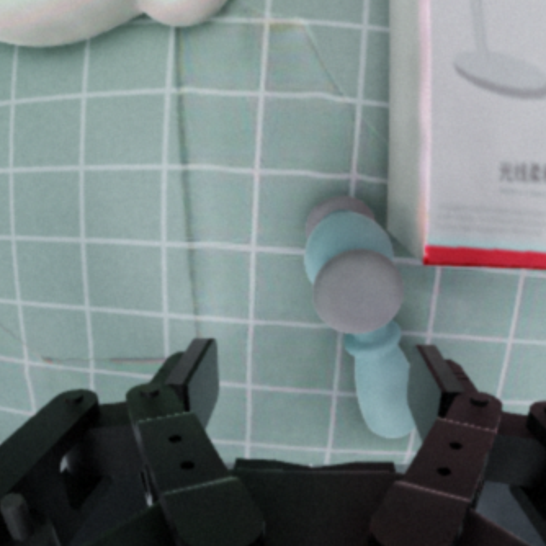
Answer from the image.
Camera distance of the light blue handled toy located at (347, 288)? 16.5 centimeters
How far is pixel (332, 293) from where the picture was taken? 16.6 centimeters
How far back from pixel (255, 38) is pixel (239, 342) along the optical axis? 3.7 centimeters
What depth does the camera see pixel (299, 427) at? 26.3 centimeters
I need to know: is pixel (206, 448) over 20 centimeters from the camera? no
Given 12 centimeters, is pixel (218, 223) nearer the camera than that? no
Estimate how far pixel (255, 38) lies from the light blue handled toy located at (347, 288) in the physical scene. 13.7 centimeters
